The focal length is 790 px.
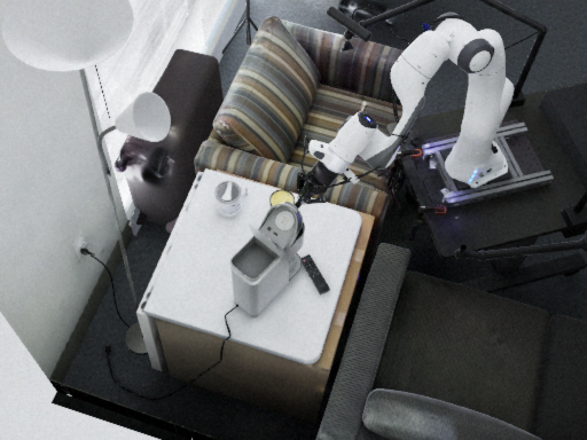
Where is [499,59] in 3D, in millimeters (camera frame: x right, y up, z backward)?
(605, 474, -2320)

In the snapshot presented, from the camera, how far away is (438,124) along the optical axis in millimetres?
2994

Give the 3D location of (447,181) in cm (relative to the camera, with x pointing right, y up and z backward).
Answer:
(55.0, 13.7, -281.2)

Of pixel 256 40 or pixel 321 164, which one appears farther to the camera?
pixel 256 40

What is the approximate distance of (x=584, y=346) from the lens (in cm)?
286.7

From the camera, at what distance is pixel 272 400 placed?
3035 millimetres

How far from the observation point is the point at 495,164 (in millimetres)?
2756

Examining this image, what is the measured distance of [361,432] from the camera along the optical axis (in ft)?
8.207

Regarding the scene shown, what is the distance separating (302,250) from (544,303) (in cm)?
128.8

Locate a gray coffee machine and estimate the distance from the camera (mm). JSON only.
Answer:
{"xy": [249, 272], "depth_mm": 2423}

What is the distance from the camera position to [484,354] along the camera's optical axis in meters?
2.832

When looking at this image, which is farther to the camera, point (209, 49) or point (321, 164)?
point (209, 49)

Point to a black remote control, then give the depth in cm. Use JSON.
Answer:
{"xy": [319, 279], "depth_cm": 268.6}

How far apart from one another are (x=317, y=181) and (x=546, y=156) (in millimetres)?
1061

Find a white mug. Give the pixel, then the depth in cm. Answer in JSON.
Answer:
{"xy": [232, 212], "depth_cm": 278.5}

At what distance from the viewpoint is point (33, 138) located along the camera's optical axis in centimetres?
236.8

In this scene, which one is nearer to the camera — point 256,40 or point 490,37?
point 490,37

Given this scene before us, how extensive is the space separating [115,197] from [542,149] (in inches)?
66.07

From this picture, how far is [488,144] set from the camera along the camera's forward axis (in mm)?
2633

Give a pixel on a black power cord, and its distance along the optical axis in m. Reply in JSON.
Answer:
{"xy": [107, 348], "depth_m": 3.245}

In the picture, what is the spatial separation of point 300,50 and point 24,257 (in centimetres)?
143.7
